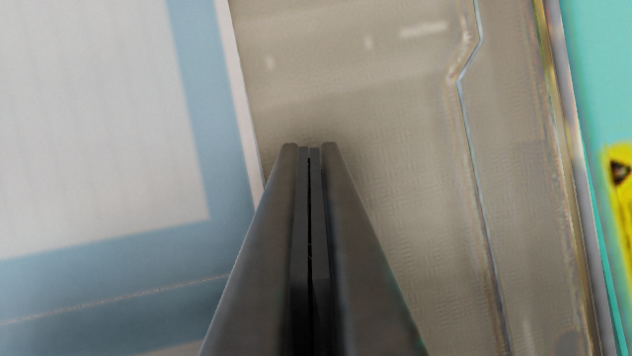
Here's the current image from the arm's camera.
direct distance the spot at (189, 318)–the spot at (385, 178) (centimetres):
6.0
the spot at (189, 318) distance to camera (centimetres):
9.1
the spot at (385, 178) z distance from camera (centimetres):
9.8
